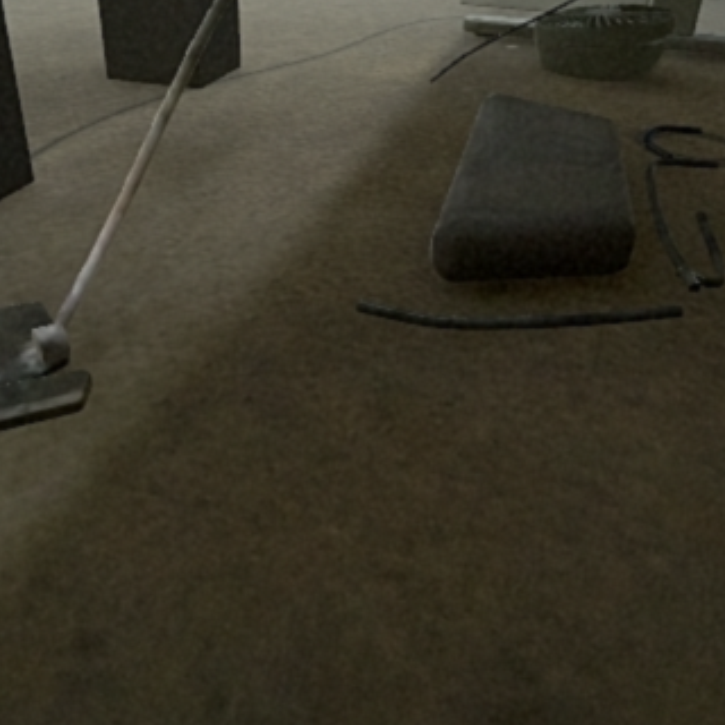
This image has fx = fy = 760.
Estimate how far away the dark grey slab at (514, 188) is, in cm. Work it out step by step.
Real span ≈ 14.6 cm
Edge pixels: (450, 188), (627, 188)
Span in pixels = 627 - 450 = 177 px
Depth = focal length · real span / span in pixels = 760 · 14.6 / 177 = 62.7 cm
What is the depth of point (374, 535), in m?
0.350
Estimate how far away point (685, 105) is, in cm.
103.3
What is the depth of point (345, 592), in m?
0.322
